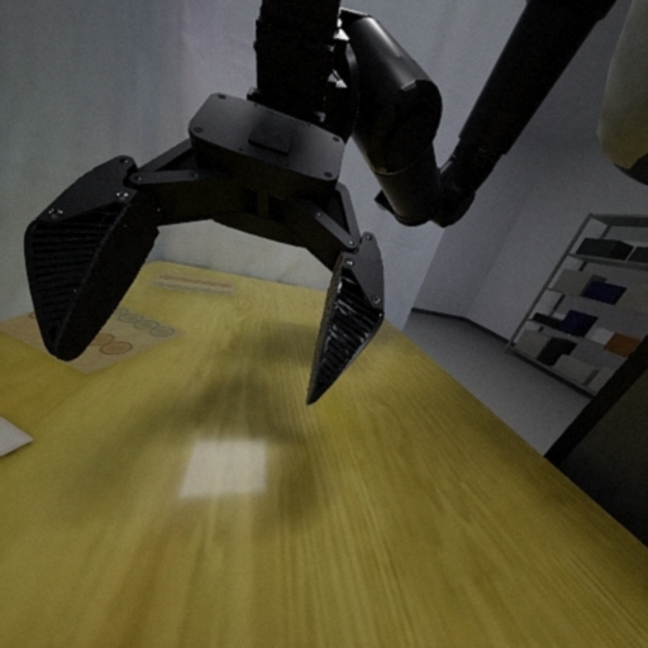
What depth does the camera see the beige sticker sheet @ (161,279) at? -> 0.483 m
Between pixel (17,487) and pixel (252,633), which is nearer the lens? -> pixel (252,633)
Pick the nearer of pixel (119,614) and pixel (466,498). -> pixel (119,614)
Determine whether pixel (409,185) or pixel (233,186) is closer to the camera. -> pixel (233,186)
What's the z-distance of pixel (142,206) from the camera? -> 0.114 m
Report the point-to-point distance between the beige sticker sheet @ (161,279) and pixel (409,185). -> 0.491 m
